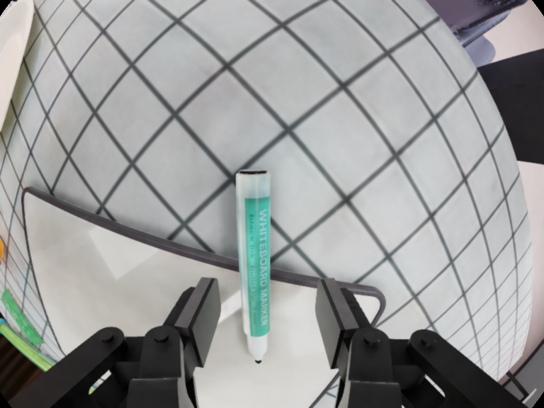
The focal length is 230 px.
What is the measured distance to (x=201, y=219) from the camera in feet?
0.390

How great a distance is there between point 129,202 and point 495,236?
0.887 ft

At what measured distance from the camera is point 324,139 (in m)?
0.109

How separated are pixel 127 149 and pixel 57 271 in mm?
130

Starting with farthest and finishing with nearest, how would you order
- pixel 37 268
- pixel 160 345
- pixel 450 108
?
pixel 37 268 → pixel 450 108 → pixel 160 345

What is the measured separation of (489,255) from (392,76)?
6.48 inches

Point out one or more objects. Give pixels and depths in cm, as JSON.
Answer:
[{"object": "marker", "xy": [256, 201], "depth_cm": 9.4}]

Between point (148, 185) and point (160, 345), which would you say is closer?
point (160, 345)

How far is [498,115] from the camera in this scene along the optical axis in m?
0.101

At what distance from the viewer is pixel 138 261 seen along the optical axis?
0.388 ft

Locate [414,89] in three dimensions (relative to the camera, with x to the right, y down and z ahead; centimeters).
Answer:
(8.1, -6.6, 10.1)

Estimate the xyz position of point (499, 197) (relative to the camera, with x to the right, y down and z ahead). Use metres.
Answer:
(0.179, -0.005, 0.115)

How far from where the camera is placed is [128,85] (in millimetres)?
102

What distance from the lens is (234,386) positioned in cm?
14.4

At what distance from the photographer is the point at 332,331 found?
0.234ft

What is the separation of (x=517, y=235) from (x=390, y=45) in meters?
0.204

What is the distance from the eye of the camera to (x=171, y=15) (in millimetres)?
92

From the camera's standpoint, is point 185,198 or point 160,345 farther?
point 185,198
